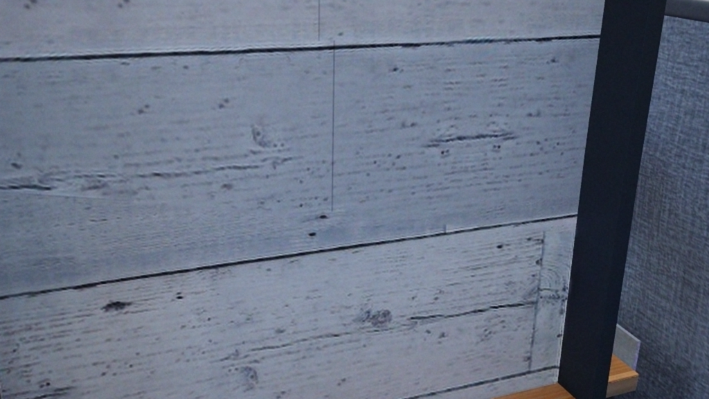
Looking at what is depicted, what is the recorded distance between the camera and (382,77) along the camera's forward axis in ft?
1.223

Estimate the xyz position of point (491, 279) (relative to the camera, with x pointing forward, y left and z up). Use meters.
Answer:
(0.444, -0.081, -0.048)

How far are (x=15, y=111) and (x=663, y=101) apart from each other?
0.436 m

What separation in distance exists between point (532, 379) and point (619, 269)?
100 mm

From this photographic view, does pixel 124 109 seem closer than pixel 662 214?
Yes

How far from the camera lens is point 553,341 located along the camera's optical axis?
48.1 centimetres

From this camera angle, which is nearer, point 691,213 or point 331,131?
point 331,131

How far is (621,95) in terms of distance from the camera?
403 millimetres

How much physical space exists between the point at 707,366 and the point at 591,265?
16.4cm

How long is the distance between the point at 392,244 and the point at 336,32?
121 millimetres

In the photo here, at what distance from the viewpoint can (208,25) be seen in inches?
13.10

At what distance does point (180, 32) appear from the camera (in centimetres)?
32.9

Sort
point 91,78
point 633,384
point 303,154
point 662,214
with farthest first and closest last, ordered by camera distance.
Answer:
1. point 662,214
2. point 633,384
3. point 303,154
4. point 91,78

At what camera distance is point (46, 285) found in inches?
13.60

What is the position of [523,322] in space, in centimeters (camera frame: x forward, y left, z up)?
(46.5, -10.5, -7.7)

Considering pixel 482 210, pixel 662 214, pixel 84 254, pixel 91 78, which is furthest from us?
pixel 662 214

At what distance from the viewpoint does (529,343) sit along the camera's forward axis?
1.552ft

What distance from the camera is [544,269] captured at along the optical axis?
17.98 inches

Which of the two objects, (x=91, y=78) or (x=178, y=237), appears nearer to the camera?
(x=91, y=78)

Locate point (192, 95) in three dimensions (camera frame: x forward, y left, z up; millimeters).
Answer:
(341, 74, 47)

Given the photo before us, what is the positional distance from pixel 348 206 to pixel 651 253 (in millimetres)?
298

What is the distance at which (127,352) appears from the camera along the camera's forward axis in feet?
1.221

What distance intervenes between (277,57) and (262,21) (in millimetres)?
18
